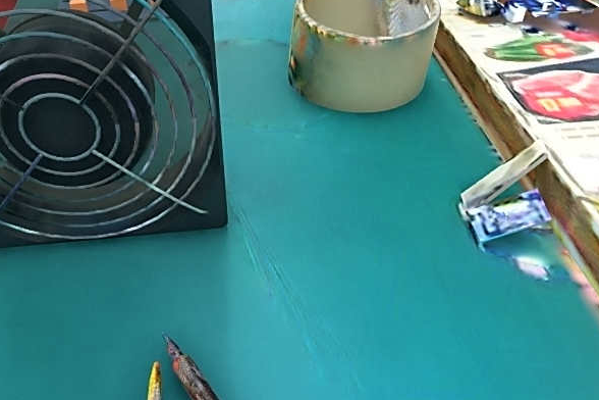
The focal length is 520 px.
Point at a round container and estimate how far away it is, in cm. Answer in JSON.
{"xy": [374, 28], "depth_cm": 34.0}
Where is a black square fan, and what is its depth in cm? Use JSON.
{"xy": [89, 120], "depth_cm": 19.5}
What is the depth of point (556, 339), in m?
0.196
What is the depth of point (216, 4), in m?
0.408
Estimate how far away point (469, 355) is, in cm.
19.3
